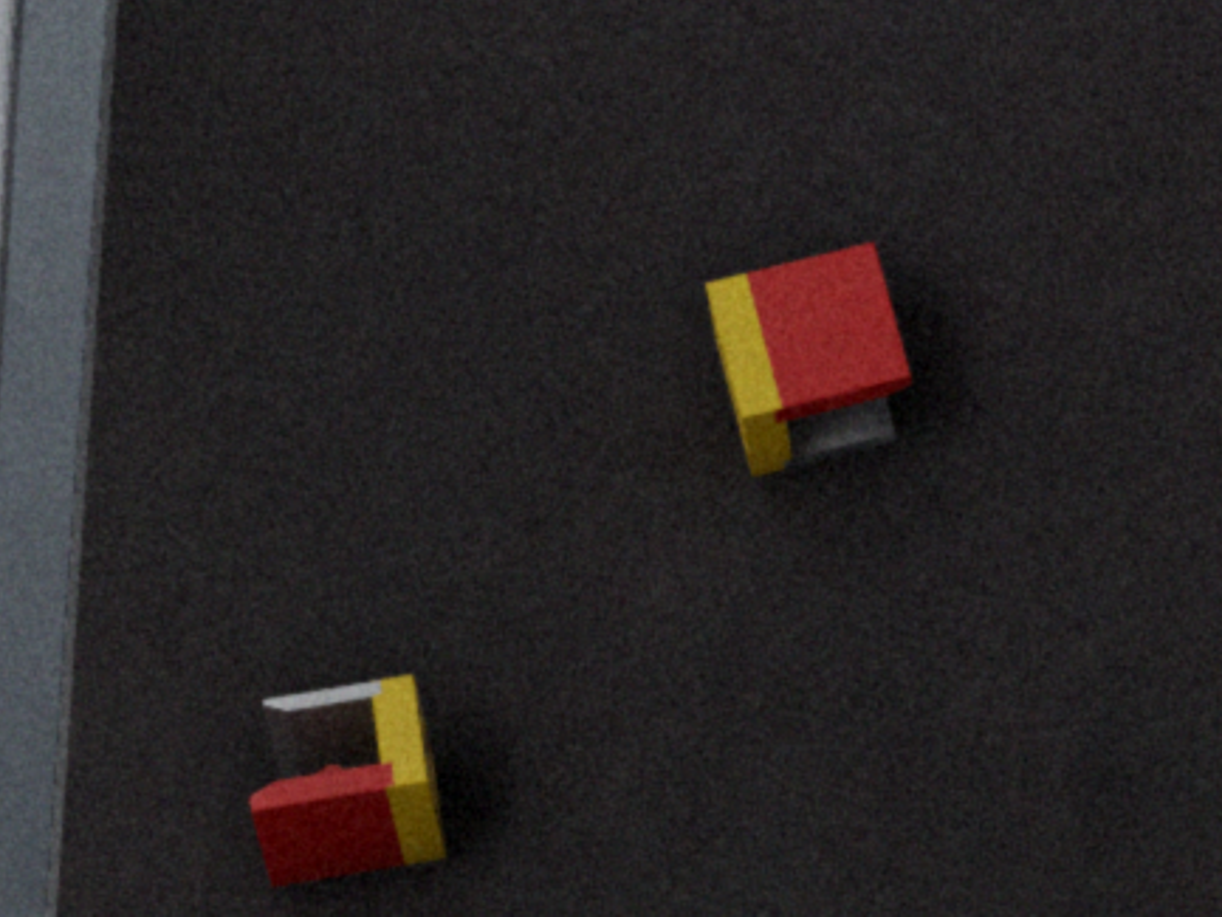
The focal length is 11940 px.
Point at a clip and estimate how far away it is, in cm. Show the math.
Pixel: (334, 746)
Opposite edges: (251, 796), (434, 765)
Size in the image = √((434 - 251)² + (796 - 765)²) = 186 px
Physical size ≈ 2.9 cm
Distance = focal length · physical size / size in the image = 11940 · 2.9 / 186 = 186.2 cm
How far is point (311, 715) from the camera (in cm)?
187.4
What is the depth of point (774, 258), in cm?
194.2
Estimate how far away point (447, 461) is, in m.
1.925
